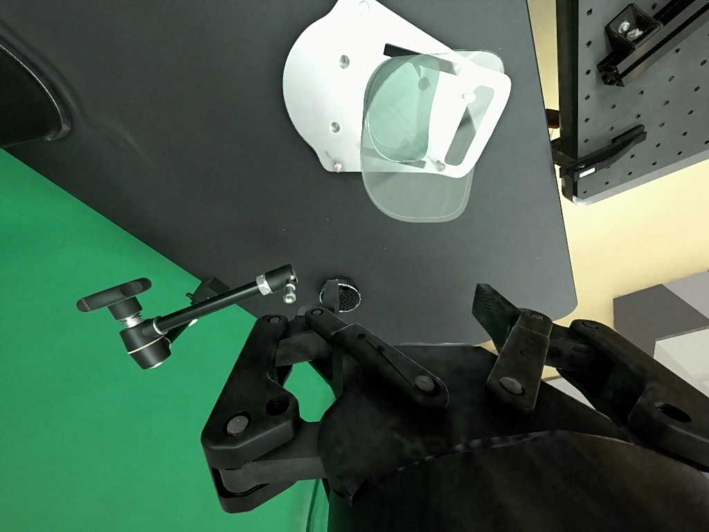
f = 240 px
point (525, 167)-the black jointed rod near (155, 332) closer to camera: The black jointed rod near (155, 332).
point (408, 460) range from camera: 5.6 centimetres.
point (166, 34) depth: 29.1 centimetres.
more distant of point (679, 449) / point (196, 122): Point (196, 122).
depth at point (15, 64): 29.7 centimetres.
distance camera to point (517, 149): 36.8 centimetres.
